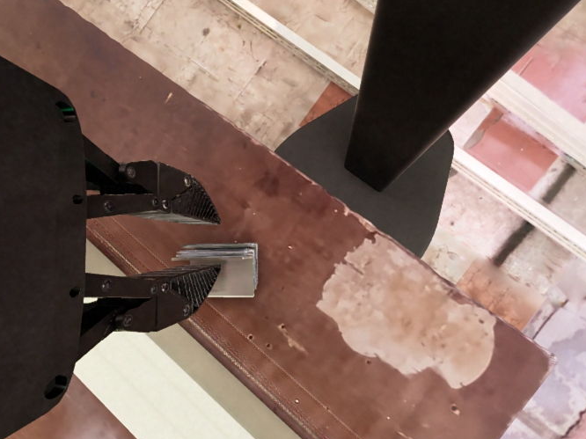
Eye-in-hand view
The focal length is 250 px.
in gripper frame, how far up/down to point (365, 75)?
up: 23.9 cm

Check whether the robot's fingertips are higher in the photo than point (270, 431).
yes

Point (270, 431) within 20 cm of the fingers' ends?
yes

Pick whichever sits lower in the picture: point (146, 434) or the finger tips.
point (146, 434)

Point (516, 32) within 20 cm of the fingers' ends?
no

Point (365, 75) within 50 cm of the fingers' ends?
yes

